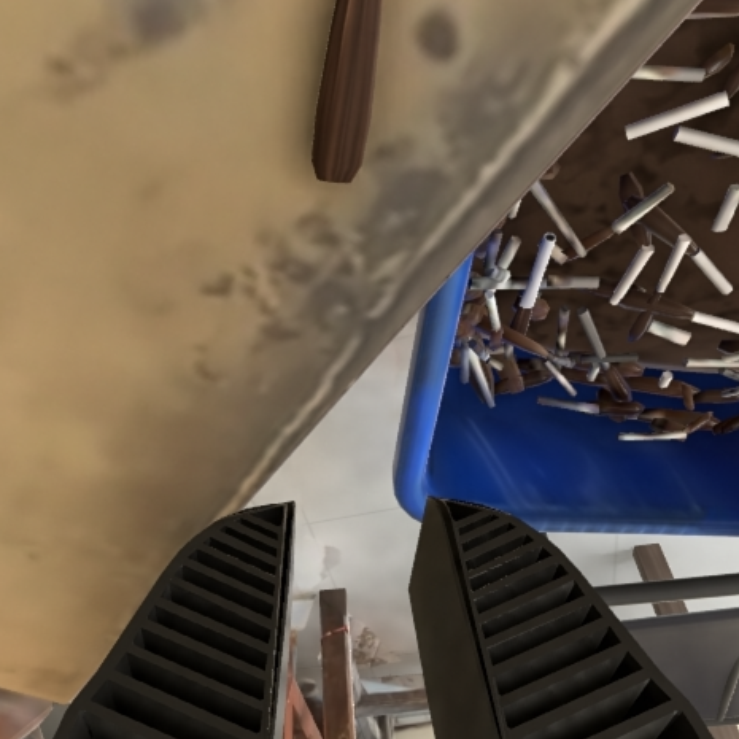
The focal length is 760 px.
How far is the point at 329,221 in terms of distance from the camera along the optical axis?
12.3 centimetres

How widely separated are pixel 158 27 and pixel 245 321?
48 mm

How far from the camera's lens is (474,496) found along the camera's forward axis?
331mm

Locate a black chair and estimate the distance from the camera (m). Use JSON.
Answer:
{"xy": [727, 687], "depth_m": 1.127}

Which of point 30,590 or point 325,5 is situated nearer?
point 325,5

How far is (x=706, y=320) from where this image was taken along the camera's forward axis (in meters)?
0.304

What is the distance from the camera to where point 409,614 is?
1759mm

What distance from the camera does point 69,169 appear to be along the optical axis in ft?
0.375

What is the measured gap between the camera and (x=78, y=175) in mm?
115

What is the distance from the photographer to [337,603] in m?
1.635

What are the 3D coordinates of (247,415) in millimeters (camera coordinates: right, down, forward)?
(-24, 9, 148)

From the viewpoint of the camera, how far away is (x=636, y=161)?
292mm

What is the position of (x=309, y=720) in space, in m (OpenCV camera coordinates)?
(-0.143, 0.835, 1.749)

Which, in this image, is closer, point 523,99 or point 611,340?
point 523,99

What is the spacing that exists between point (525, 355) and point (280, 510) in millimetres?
302

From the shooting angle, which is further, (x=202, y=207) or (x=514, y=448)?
(x=514, y=448)

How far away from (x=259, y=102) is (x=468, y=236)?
1.53 inches

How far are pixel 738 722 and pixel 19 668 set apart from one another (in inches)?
50.73
